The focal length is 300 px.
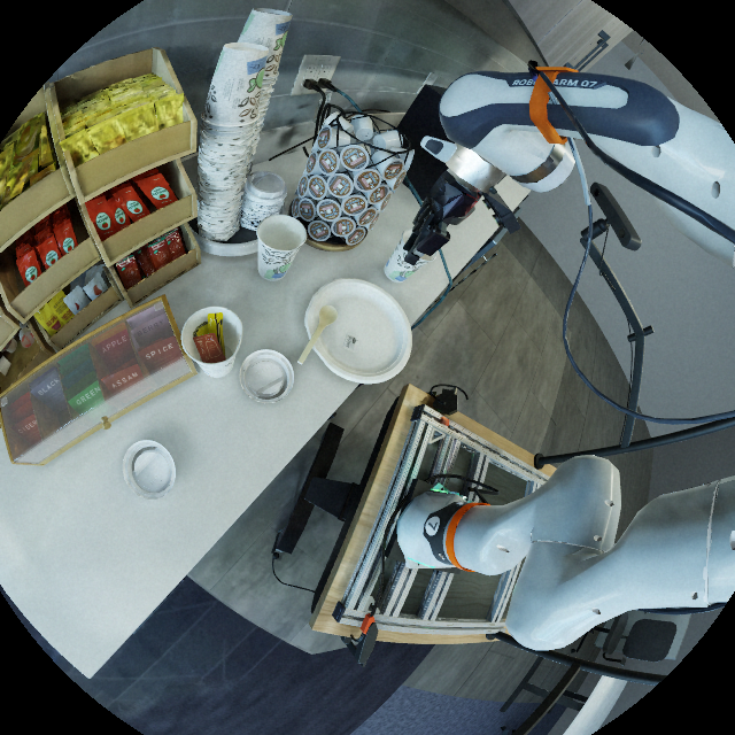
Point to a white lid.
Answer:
(147, 479)

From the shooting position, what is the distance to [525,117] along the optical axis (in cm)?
15.4

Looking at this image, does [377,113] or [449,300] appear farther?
[449,300]

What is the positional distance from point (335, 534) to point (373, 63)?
179.8cm

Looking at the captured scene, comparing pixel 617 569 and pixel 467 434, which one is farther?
pixel 467 434

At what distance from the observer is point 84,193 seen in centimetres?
18.1

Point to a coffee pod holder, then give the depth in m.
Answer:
[341,162], 0.417 m

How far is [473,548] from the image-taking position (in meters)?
0.34

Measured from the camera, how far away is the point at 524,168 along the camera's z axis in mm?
244

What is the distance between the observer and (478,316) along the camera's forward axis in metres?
2.08

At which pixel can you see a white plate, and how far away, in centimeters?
(360, 303), 61.2 centimeters

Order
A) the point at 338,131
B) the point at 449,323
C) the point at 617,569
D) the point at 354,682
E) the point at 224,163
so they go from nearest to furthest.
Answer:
the point at 617,569, the point at 224,163, the point at 338,131, the point at 354,682, the point at 449,323

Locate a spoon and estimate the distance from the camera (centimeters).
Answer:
(329, 312), 57.2 centimeters

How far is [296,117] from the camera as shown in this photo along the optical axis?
573 millimetres

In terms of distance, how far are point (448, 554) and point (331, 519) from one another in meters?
1.01

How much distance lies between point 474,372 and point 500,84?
73.02 inches

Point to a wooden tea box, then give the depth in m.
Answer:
(60,400), 0.251 m

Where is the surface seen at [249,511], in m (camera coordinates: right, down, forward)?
(-0.513, 0.629, 1.118)

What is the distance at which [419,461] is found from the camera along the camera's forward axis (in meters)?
0.60

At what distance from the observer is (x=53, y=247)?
0.22 metres

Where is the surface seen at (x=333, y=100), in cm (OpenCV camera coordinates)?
(-9.6, -75.4, 59.4)

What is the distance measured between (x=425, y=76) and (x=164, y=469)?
138.5 centimetres
